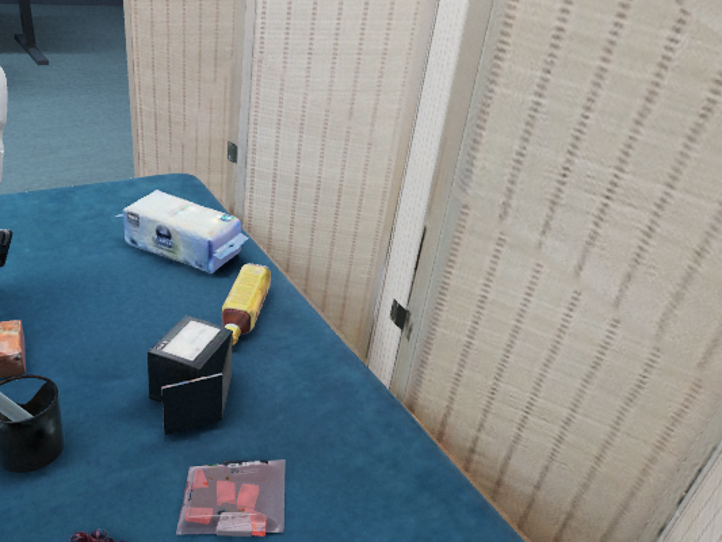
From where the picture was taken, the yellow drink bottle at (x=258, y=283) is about 117.0cm away.
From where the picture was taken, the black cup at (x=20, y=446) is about 81.3cm away.
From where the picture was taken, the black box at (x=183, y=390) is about 88.8cm away.
